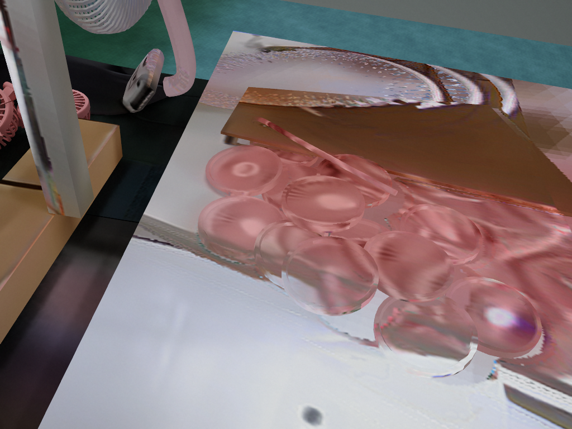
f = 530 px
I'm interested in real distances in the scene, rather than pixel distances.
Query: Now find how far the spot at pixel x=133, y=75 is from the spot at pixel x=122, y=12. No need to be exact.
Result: 5 inches
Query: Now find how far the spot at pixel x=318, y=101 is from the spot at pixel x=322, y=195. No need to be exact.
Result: 9 inches
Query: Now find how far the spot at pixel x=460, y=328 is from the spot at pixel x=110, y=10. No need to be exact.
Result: 22 inches
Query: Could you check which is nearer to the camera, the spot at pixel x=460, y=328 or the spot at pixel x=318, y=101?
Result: The spot at pixel x=460, y=328
